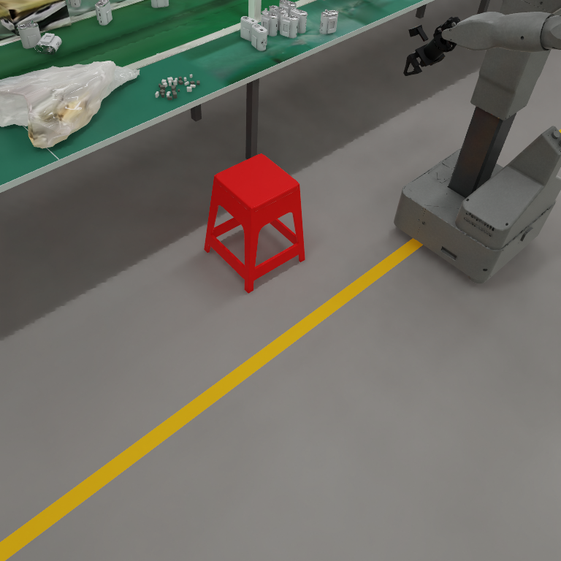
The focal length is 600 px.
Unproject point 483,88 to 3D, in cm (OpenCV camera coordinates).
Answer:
(75.1, -70.8, 220.8)

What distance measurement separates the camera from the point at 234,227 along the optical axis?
2.642 metres

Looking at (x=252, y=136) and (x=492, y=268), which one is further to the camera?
(x=252, y=136)

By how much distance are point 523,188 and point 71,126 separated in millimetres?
1647

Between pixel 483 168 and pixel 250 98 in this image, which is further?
pixel 250 98

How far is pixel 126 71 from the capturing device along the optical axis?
2.125 m

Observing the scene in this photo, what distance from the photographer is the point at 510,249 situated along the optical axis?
8.082 feet

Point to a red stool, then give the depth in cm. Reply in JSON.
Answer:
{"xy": [250, 199], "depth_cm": 221.8}

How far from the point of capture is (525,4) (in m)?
1.935

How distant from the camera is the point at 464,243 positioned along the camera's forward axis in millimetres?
2435

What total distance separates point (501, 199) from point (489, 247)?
192 millimetres

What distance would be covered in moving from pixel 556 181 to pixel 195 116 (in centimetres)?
183.3

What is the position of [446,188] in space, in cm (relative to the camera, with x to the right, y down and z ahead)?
(72.1, -40.1, 259.6)

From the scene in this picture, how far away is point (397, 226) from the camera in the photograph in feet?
8.811

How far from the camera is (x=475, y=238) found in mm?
2390

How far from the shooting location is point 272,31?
2412 millimetres

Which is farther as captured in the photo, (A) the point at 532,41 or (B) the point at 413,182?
(B) the point at 413,182

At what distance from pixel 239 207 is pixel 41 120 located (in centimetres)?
75.0
